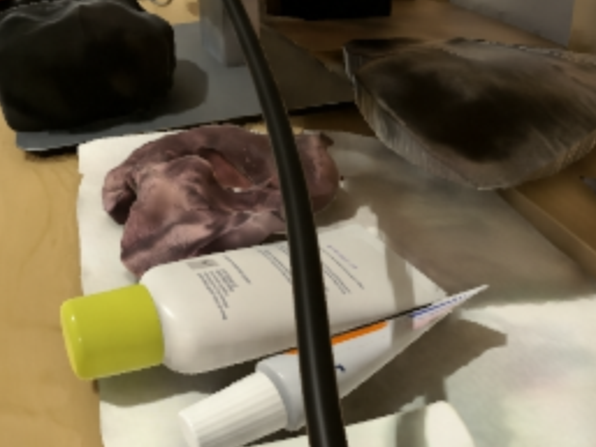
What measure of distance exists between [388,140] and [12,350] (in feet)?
0.603

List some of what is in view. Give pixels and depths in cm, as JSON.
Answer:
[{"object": "black cloth", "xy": [103, 63], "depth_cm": 29.0}, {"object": "brown bag", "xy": [481, 100], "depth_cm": 26.4}]

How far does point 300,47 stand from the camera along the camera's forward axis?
0.429 m

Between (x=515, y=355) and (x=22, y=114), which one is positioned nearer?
(x=515, y=355)

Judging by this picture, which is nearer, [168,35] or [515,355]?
[515,355]

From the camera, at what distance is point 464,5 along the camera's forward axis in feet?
1.962

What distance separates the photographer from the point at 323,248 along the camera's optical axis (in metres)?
0.201

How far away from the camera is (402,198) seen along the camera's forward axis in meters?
0.258

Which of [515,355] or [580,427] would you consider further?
[515,355]

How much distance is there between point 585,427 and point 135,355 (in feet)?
0.429

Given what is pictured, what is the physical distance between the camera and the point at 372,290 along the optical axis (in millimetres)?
184

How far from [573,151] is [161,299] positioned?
208mm

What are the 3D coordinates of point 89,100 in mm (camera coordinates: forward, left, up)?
(299, 114, 68)

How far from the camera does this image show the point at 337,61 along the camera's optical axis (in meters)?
0.385

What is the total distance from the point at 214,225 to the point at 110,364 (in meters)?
0.068

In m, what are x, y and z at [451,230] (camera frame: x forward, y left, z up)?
(0.236, -0.064, -0.003)

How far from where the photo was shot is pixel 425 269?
21.4 centimetres

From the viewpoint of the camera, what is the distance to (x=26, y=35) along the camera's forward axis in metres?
0.277
